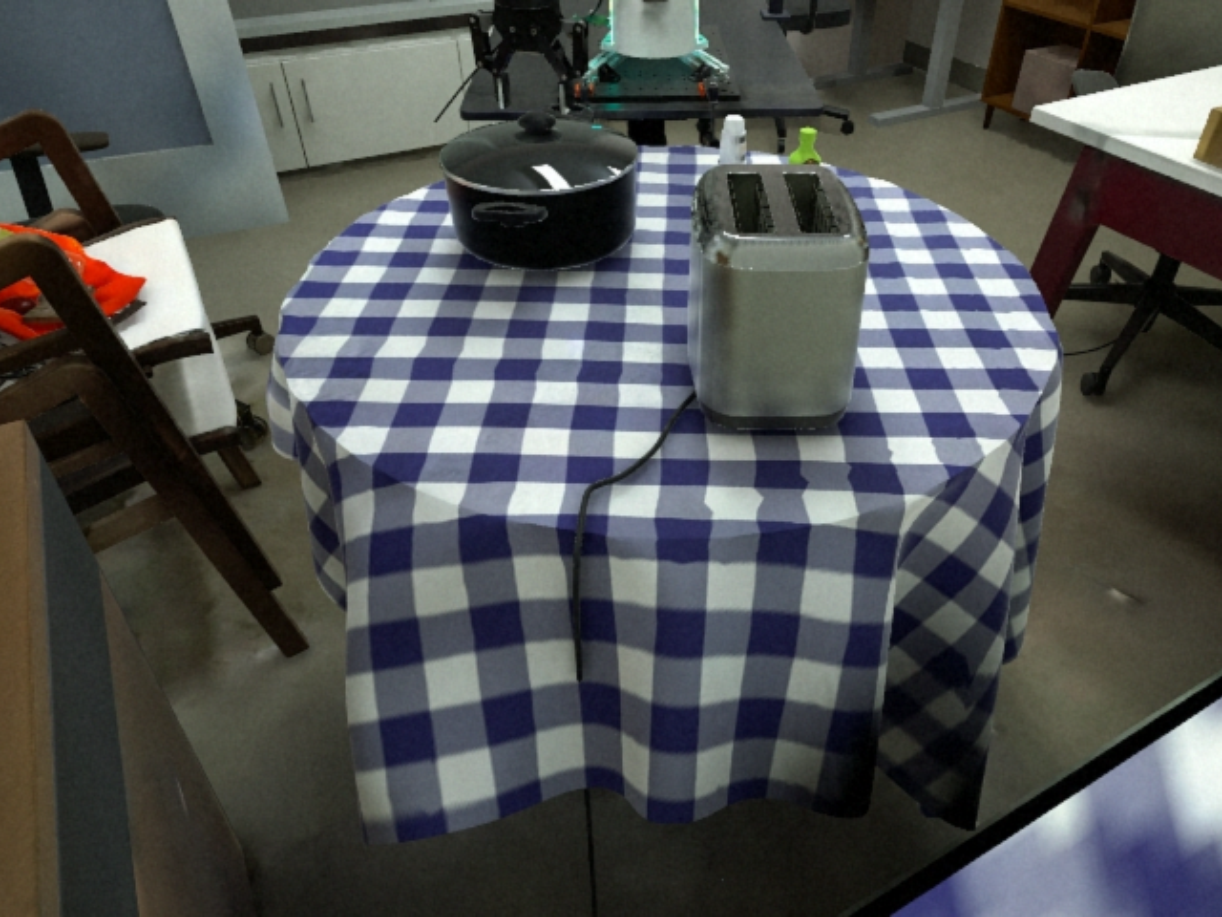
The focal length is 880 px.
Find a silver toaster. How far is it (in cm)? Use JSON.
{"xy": [757, 235], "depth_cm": 76.2}
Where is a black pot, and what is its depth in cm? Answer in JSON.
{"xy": [600, 220], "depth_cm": 107.4}
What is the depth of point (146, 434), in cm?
120.3
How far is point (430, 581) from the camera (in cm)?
76.2
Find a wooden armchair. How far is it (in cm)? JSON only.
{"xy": [130, 449], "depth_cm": 120.5}
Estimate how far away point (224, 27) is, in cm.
251.4
